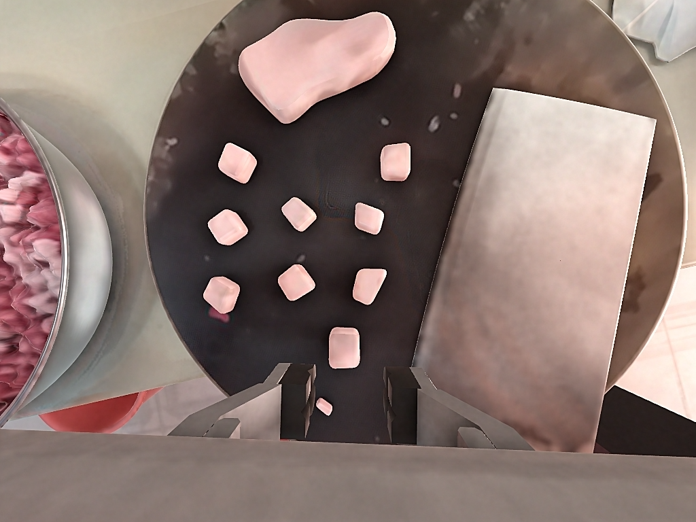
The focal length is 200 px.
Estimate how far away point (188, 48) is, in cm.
16.5
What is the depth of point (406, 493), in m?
0.026
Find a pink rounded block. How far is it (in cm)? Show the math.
Position in the image: (346, 346)
Edge pixels: (328, 347), (359, 347)
Size in the image = 359 − 328 = 31 px
Actual size ≈ 1.6 cm
Distance = focal length × actual size ÷ size in the image = 200 × 1.6 ÷ 31 = 10.3 cm
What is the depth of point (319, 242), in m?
0.118
